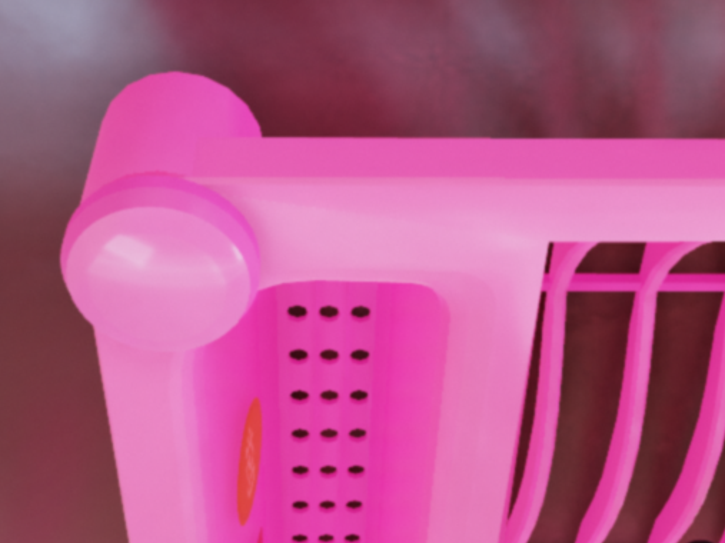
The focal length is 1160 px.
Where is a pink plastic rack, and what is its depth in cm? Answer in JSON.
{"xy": [160, 295], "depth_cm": 17.1}
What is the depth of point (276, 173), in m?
0.169
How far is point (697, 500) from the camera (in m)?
0.283
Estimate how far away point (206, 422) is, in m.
0.210
